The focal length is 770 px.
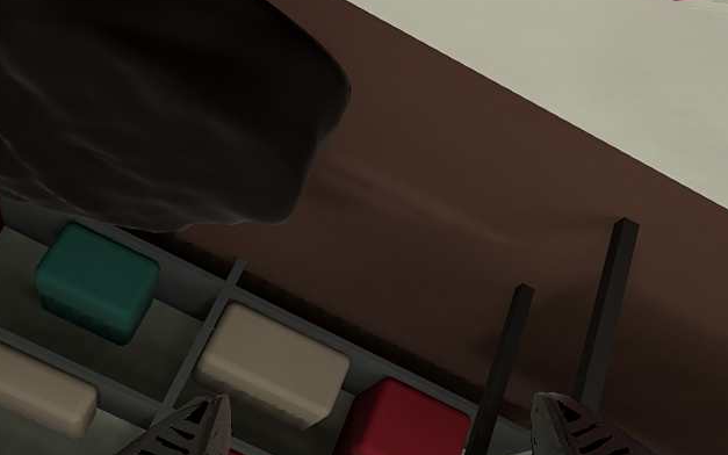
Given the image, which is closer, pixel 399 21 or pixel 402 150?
pixel 399 21

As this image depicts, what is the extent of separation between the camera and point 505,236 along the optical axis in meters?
1.92

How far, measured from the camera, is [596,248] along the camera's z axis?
1.82 meters

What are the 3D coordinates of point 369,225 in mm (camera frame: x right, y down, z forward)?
(16, -5, 2127)

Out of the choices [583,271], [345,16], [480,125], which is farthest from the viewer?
[583,271]

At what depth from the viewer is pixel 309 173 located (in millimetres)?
2013

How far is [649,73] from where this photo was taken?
0.36m

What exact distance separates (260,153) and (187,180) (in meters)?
0.19

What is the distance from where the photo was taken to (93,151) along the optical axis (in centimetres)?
160.2

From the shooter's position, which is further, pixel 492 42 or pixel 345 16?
pixel 345 16

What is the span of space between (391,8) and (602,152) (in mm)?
1242

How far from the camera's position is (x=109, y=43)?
1.33 meters

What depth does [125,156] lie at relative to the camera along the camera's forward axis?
1.54 meters

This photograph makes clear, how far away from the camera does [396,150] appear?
1.78m

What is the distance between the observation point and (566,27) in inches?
13.90

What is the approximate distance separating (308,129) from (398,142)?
290 mm

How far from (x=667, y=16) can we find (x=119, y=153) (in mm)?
1363

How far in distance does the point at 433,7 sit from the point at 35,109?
1371 mm

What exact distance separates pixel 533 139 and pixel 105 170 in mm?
906

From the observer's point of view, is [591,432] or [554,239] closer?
[591,432]

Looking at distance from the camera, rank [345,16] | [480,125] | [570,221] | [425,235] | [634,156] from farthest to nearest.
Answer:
[425,235] → [570,221] → [480,125] → [345,16] → [634,156]

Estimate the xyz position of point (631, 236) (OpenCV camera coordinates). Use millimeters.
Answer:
(578, 19, 1663)

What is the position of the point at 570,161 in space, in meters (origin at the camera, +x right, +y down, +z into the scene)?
(0.429, -0.136, 1.593)
